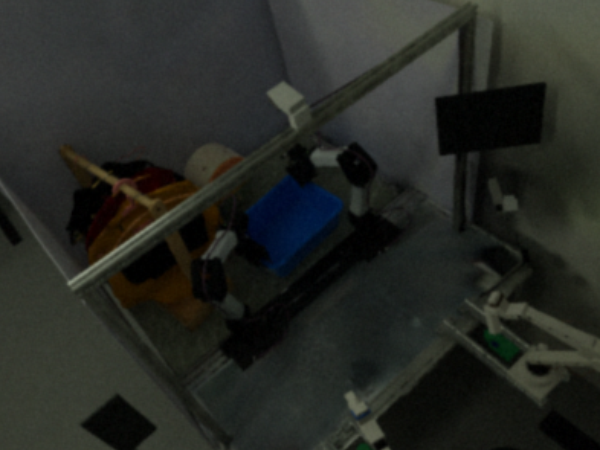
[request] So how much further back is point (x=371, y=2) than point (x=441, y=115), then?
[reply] 24 cm
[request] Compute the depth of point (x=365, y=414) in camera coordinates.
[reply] 133 cm
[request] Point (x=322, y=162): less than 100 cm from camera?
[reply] nope
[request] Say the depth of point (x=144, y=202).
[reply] 171 cm
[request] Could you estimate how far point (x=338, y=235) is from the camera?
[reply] 220 cm
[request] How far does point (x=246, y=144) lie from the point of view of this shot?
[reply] 257 cm
